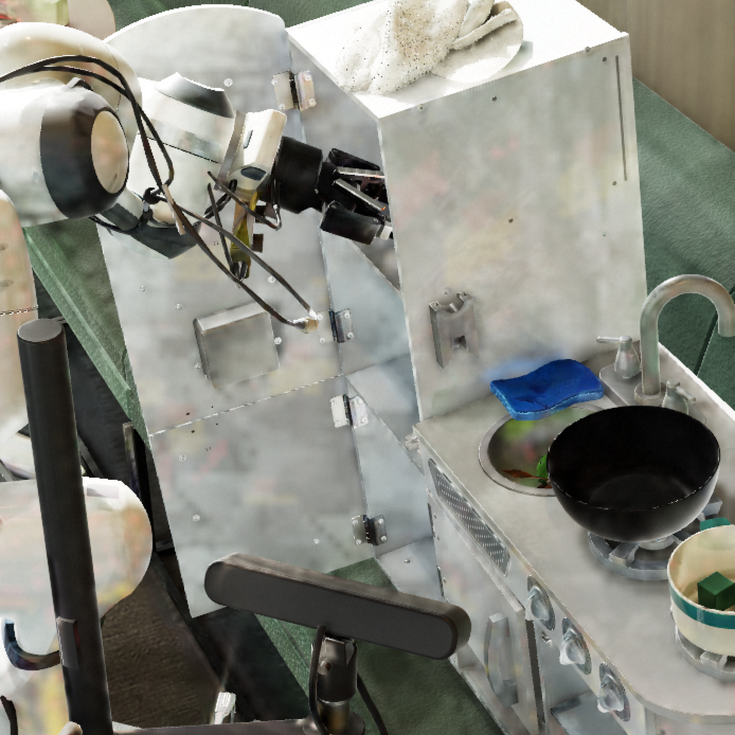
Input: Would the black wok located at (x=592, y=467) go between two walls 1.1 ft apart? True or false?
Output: True
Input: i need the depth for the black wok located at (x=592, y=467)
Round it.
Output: Roughly 7 ft
